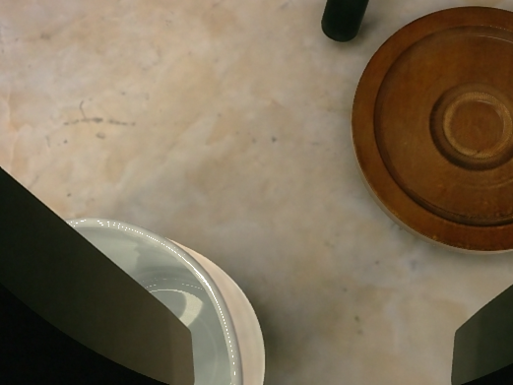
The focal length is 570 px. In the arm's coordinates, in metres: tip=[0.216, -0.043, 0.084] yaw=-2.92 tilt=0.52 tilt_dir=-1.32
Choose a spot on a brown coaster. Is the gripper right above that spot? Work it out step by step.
Brown coaster: pixel (480, 81)
Spot straight below the gripper: (324, 333)
Offset right in the picture ≈ 0.071 m
Offset up in the picture ≈ 0.109 m
Picture right, in the arm's axes = (cos(yaw), sin(yaw)) = (cos(-2.92), sin(-2.92)) = (-0.976, -0.220)
Picture up, in the arm's axes = (-sin(yaw), cos(yaw)) = (0.220, -0.976)
Move = offset right · picture right + offset up · picture up = 0.071 · (-0.976, -0.220) + 0.109 · (0.220, -0.976) = (-0.045, -0.122) m
New position = tip + move = (0.216, -0.043) + (-0.045, -0.122) = (0.171, -0.165) m
Length of the move = √((-0.045)² + (-0.122)²) = 0.130 m
Lined up (within 0.02 m)? 0.130 ≥ 0.02, so no
